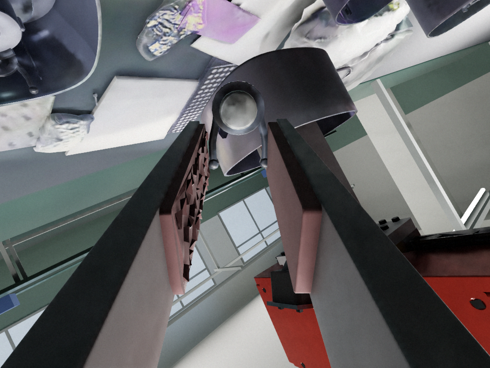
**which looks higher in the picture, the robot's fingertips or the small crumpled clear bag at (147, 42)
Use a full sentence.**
In the picture, the small crumpled clear bag at (147, 42) appears higher than the robot's fingertips.

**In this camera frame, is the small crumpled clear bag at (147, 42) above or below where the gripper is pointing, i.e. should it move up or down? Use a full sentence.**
In image space, the end effector points at the small crumpled clear bag at (147, 42) after moving up.

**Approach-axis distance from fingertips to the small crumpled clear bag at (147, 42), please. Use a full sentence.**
The fingertips would draw even with the small crumpled clear bag at (147, 42) after a forward move of 11.1 inches.

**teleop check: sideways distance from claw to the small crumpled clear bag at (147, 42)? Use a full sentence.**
The lateral offset of the small crumpled clear bag at (147, 42) from the gripper fingertips is 4.3 inches left.

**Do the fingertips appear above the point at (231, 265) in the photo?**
Yes.

